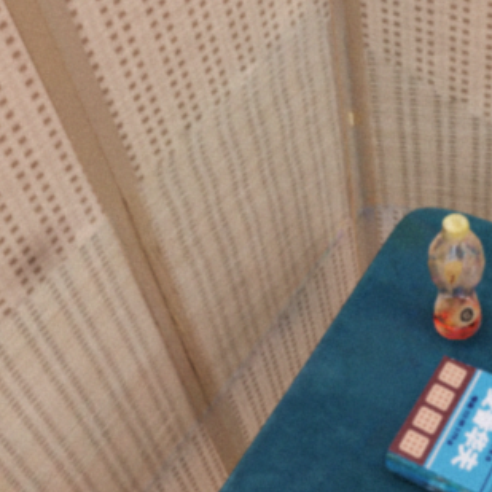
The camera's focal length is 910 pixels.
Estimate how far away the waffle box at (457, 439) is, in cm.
118.3
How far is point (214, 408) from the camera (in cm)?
167.9
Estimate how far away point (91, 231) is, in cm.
123.7
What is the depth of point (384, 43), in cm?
151.2
